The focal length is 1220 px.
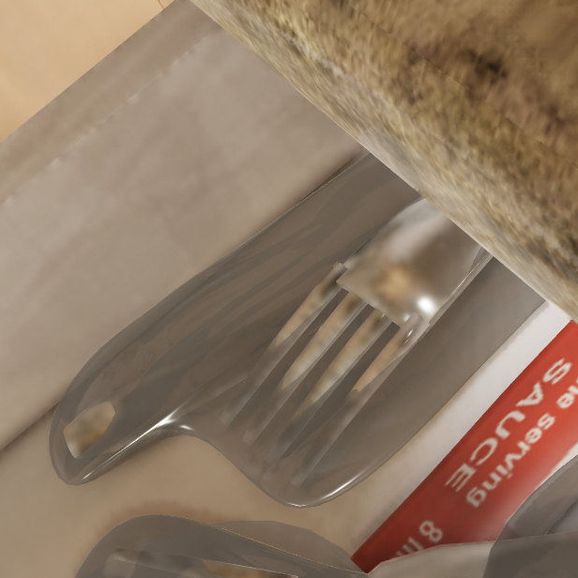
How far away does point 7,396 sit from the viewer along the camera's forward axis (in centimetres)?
26.5

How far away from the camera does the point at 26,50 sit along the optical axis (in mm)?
384

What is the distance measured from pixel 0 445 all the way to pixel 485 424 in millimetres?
112

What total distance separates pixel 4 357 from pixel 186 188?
2.07 inches

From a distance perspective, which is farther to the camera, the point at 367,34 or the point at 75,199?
the point at 75,199

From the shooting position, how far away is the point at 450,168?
0.373 feet

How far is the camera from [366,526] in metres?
0.227

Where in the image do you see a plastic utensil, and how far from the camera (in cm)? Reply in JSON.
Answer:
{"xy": [382, 315], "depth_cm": 24.1}

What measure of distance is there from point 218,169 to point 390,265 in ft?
0.145

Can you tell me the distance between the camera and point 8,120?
1.294ft

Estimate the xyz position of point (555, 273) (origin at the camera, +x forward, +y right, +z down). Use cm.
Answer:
(10.7, 2.3, -0.1)

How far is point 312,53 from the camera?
12.9 cm

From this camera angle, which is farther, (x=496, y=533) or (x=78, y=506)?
(x=78, y=506)

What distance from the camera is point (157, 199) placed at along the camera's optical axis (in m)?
0.257

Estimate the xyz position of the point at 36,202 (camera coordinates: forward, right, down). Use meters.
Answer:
(0.241, -0.050, -0.017)

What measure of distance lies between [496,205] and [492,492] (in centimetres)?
11.5

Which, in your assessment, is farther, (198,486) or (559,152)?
(198,486)

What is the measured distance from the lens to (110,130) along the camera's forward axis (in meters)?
0.241
